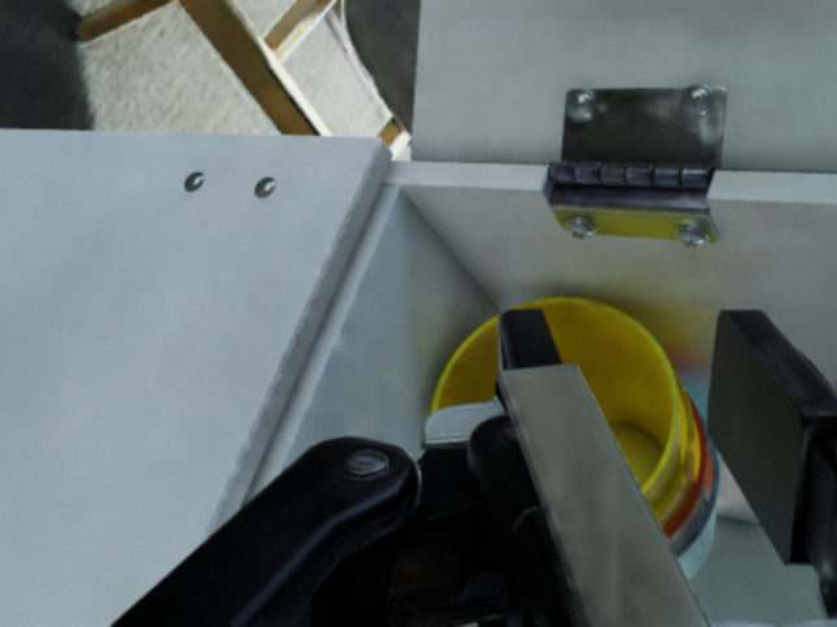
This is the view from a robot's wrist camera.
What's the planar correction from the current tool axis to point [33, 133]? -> left 182 mm; down 23 mm
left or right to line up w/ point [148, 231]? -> left
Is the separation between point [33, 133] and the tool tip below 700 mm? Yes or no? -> yes
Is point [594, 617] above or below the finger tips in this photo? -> below
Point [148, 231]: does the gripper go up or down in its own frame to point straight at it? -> down
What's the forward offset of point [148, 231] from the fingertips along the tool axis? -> 179 mm
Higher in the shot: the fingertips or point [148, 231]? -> point [148, 231]
